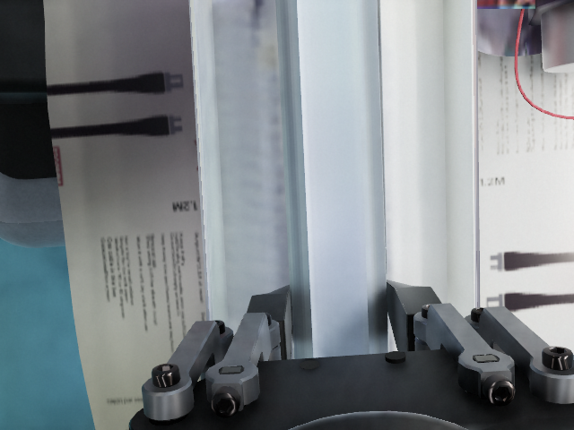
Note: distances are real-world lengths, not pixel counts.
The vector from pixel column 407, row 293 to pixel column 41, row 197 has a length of 0.69 metres.
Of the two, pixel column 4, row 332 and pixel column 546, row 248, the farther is pixel column 4, row 332.
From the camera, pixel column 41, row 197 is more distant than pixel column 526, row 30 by 0.48 metres.
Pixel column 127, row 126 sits 0.31 metres from the camera.
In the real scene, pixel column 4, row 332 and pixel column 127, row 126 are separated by 0.95 metres, point to point.
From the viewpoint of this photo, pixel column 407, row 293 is 0.19 metres away.
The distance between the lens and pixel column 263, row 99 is 0.23 metres.
